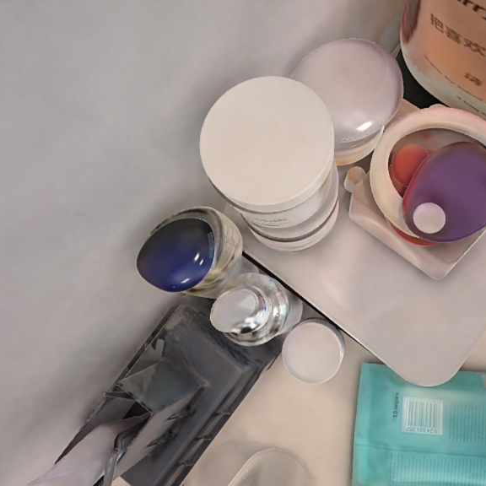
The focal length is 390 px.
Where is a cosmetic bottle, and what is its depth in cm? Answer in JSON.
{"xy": [245, 299], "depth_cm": 21.7}
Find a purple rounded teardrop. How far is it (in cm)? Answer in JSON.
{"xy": [448, 182], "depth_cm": 22.7}
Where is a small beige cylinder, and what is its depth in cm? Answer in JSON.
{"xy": [350, 177], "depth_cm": 25.5}
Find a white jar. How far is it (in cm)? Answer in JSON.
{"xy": [269, 220], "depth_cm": 19.9}
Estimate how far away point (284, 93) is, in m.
0.174
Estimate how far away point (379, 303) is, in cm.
25.8
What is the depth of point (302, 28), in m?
0.235
